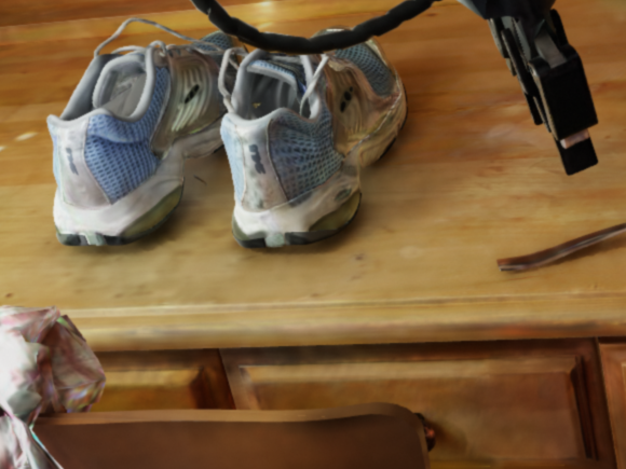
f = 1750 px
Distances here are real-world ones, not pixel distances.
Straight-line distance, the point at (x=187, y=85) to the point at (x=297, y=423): 41.3 centimetres.
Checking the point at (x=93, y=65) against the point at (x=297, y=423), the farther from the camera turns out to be the point at (x=93, y=65).
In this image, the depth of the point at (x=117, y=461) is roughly 102.8 centimetres.
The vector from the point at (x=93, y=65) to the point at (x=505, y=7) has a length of 39.8 centimetres.
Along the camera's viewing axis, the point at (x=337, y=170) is 122.7 centimetres out.
